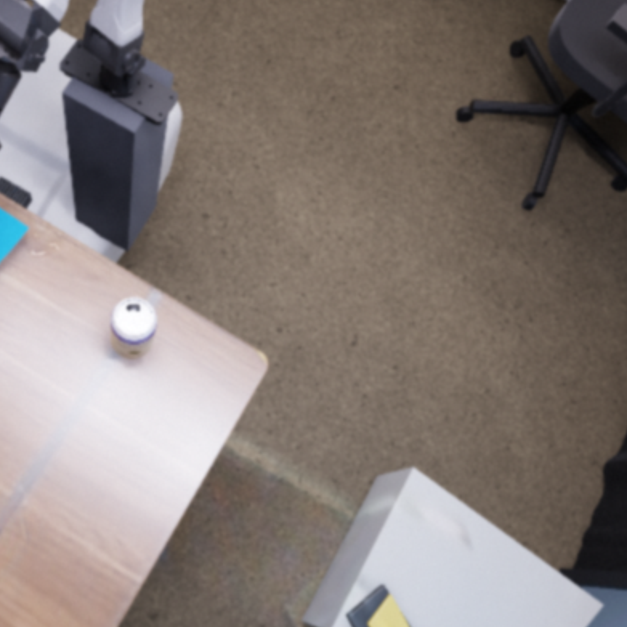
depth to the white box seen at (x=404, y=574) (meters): 1.67
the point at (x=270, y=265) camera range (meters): 2.12
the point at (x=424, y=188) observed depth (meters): 2.35
